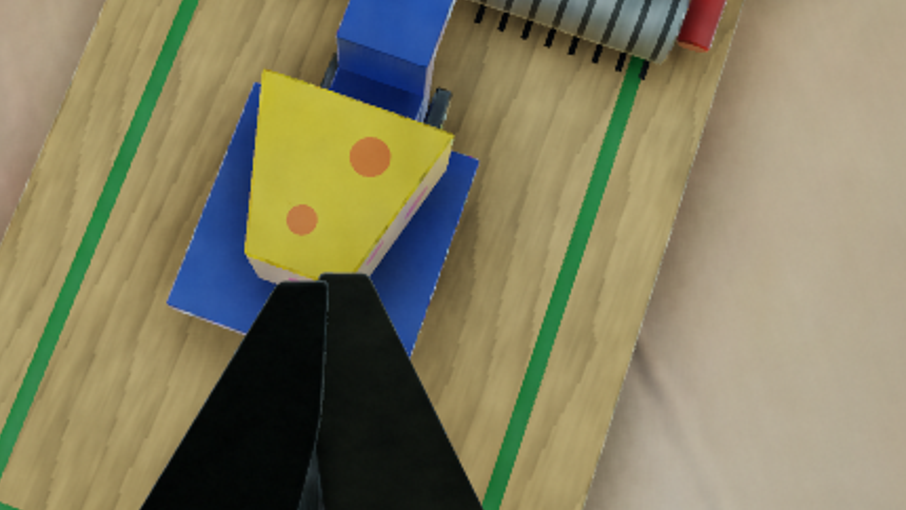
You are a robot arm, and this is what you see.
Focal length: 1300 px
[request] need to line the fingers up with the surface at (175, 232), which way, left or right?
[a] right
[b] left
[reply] [b] left
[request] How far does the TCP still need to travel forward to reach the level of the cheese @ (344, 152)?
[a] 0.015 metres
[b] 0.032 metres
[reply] [b] 0.032 metres
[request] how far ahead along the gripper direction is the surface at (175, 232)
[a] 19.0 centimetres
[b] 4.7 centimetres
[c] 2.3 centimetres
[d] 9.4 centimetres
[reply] [b] 4.7 centimetres
